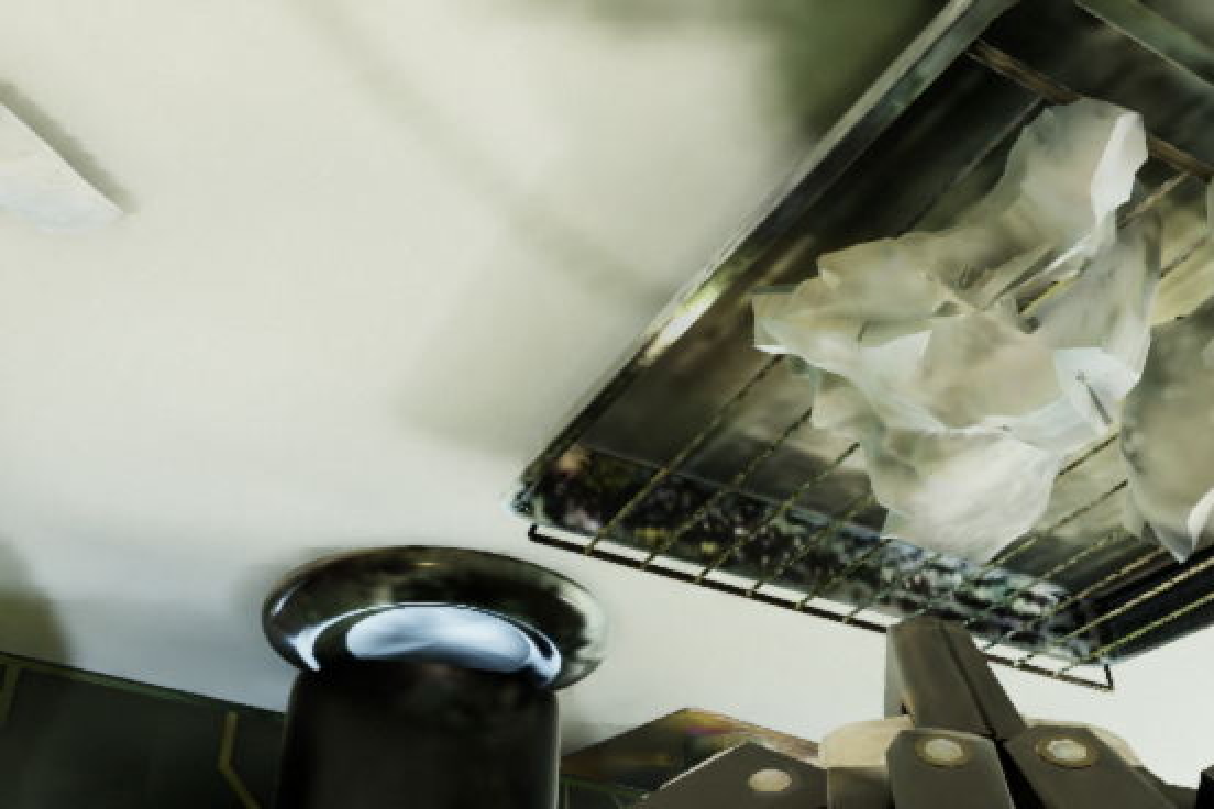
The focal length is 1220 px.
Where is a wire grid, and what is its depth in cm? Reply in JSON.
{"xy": [680, 577], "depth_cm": 44.3}
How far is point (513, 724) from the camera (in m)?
0.564
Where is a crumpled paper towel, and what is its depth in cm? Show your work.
Pixel: (977, 423)
Endpoints: (850, 437), (1162, 247)
Span in pixels = √((1162 - 850)² + (437 - 247)²) = 365 px
Actual span ≈ 9.1 cm
Distance from the camera = focal length · actual span / span in pixels = 1220 · 9.1 / 365 = 30.4 cm
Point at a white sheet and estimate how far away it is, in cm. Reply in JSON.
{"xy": [62, 194], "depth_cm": 29.3}
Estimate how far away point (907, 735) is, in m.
0.127
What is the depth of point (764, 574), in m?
0.458
